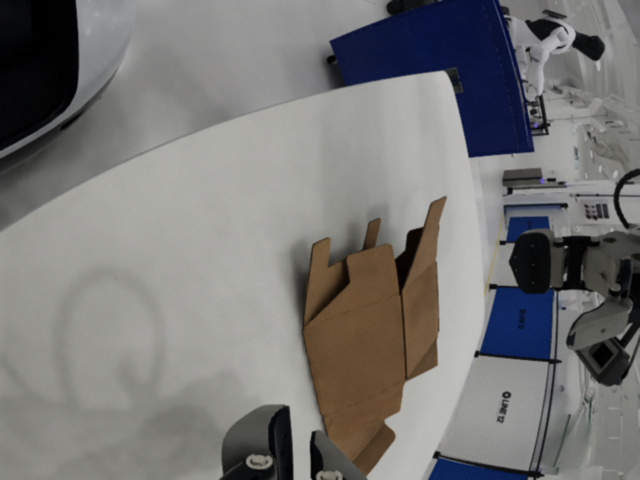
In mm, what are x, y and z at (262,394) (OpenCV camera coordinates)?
(-34, 91, 167)

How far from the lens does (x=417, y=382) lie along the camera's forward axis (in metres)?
0.35

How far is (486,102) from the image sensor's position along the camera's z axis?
101.6cm

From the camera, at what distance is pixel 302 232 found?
19.4 centimetres

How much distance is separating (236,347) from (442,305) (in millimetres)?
336

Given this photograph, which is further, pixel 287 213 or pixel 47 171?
pixel 47 171

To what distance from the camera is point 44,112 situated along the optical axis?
373 mm

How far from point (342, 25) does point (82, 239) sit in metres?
1.84

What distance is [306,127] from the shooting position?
196 mm

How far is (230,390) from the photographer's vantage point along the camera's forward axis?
0.15 m

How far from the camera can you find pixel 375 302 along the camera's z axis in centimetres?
20.9

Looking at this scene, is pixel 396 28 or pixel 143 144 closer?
pixel 143 144

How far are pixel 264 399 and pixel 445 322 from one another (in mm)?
340

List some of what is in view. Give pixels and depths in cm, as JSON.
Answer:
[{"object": "brown cardboard carton", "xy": [365, 369], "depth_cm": 21.3}]

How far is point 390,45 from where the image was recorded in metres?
1.10

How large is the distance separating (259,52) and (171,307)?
3.928 ft

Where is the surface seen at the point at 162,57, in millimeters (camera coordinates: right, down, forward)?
(-474, -547, 751)

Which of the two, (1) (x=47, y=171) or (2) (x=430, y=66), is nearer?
(1) (x=47, y=171)
